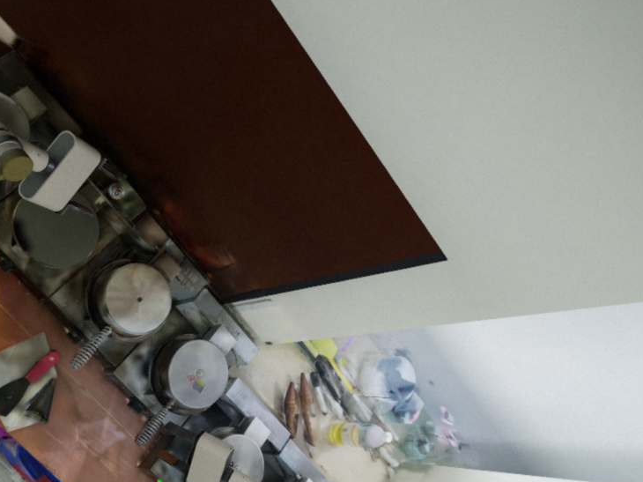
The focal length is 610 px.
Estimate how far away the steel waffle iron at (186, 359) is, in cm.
164.4
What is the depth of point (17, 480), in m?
1.853
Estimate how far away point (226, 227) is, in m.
1.516
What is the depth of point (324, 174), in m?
1.204
